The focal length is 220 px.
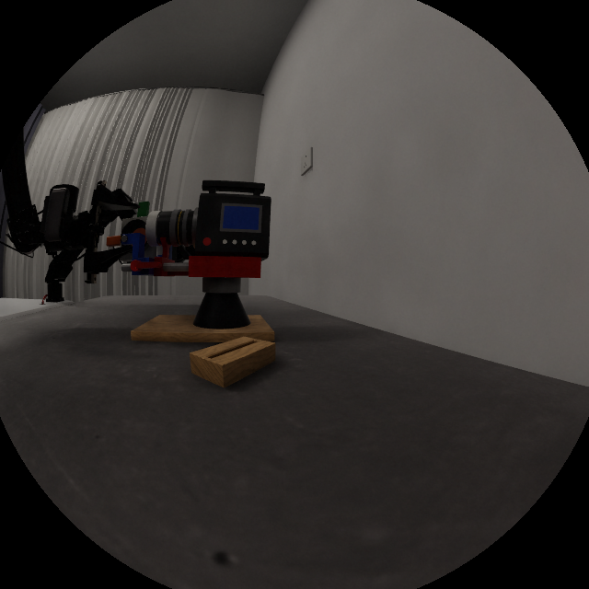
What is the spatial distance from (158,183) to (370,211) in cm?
175.2

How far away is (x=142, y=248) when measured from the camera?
0.786 ft

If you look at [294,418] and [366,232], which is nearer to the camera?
[294,418]

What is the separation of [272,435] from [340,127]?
69.0 cm

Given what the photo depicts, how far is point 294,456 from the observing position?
0.271 feet

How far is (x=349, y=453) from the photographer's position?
8.4cm

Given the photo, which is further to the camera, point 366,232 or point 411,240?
point 366,232

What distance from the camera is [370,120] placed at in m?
0.375

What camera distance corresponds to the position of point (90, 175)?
1.106 m

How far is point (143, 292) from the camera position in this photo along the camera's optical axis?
1.437 m

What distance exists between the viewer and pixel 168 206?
1457 millimetres

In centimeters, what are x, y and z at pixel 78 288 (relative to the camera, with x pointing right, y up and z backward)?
(-177.9, 4.9, -118.7)

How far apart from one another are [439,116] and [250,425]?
46.4cm

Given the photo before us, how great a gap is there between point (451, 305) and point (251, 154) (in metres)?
1.977

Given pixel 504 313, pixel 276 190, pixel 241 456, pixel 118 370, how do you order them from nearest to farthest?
pixel 241 456, pixel 118 370, pixel 504 313, pixel 276 190

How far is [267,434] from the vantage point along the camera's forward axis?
0.099 metres

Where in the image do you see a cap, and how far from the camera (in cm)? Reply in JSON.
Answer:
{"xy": [151, 219], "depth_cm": 25.2}

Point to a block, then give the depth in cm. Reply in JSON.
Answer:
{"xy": [243, 351], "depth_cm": 17.8}

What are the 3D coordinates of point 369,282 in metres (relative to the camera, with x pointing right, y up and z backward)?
(0.153, 0.024, -0.431)
